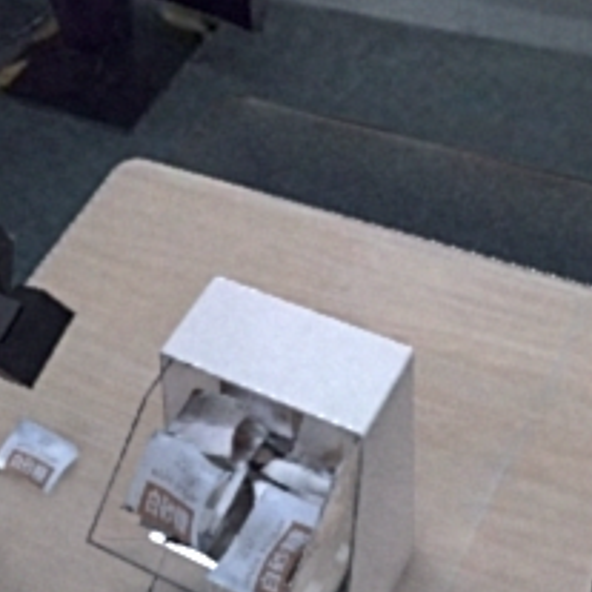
From the camera, pixel (564, 467) is more distant than pixel (321, 413) by 24 centimeters.
The straight-line distance between pixel (564, 467) and the sachet located at (173, 484) is 35 centimeters.
Pixel (115, 67) is at a depth of 233 centimeters.
